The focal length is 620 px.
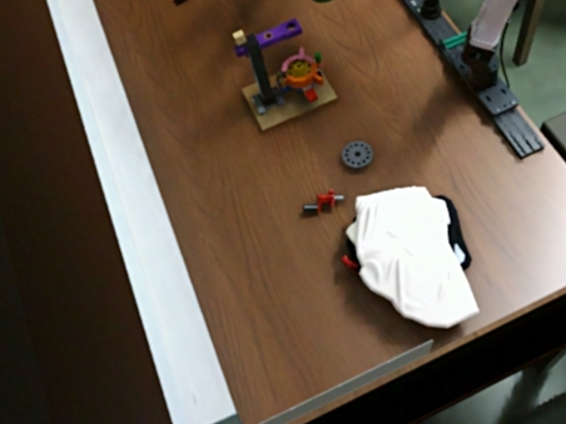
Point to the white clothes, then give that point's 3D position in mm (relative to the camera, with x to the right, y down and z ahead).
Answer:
(412, 225), at (253, 27, 1192)

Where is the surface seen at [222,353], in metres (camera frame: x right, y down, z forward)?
(-0.119, 0.279, 1.236)

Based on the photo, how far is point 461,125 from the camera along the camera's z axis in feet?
4.54

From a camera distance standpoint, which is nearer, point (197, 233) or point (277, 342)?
point (277, 342)

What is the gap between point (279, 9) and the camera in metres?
1.63

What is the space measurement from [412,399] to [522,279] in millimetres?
515

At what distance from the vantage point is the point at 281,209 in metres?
1.36

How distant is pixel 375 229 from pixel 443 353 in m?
0.63

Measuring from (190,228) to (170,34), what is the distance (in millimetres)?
589

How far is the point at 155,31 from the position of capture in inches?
65.49

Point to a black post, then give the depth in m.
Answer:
(256,65), 1.342 m

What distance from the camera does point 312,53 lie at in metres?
1.55

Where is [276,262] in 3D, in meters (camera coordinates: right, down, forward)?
(-0.014, 0.105, 1.305)

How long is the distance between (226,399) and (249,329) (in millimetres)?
155

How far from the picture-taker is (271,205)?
53.86 inches

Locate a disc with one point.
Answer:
(355, 154)

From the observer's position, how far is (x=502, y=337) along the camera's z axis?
2.178 feet

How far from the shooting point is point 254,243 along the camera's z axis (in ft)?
4.37

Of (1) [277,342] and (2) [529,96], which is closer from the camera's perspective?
(1) [277,342]

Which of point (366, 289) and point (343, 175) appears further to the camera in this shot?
point (343, 175)
